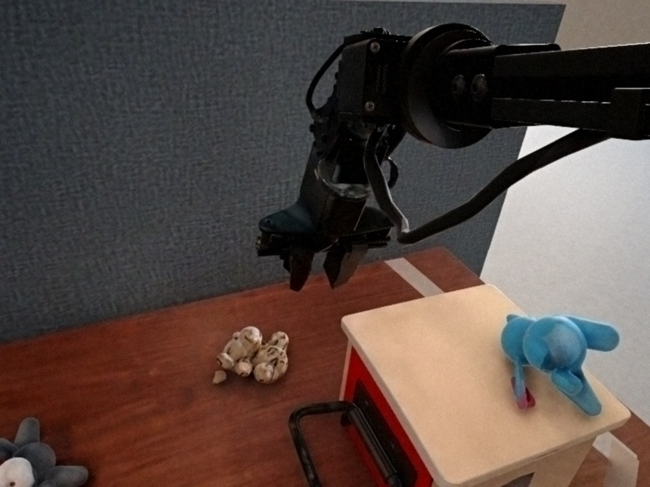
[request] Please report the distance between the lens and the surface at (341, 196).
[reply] around 310 millimeters
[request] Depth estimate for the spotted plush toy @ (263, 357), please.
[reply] around 460 millimeters
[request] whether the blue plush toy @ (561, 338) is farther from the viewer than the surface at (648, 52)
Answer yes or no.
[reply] yes
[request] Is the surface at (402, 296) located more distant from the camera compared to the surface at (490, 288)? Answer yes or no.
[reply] yes
